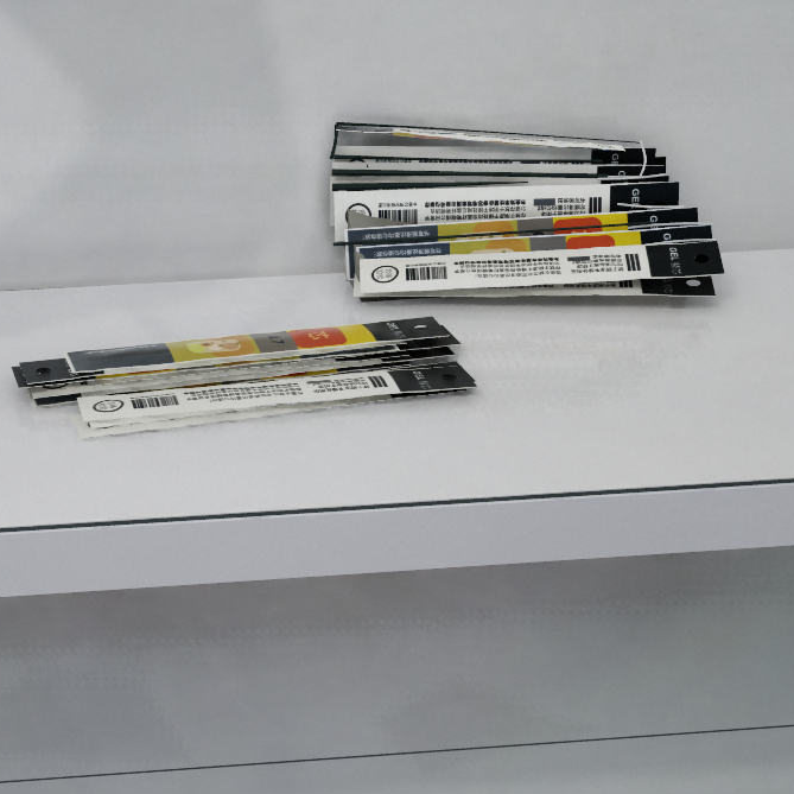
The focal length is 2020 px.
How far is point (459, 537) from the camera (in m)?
0.813
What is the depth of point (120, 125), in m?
1.018
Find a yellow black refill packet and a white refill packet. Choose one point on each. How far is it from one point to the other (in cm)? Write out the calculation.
Yellow black refill packet: pixel (209, 351), depth ≈ 92.0 cm
White refill packet: pixel (208, 399), depth ≈ 89.2 cm
Gap in the image plane ≈ 2.2 cm
Depth gap = 92.0 - 89.2 = 2.8 cm
Total distance = sqrt(gap in the image plane^2 + depth gap^2) = sqrt(2.2^2 + 2.8^2) = 3.6 cm
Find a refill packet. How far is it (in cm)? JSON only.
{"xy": [258, 413], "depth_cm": 88.9}
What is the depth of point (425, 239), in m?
1.016
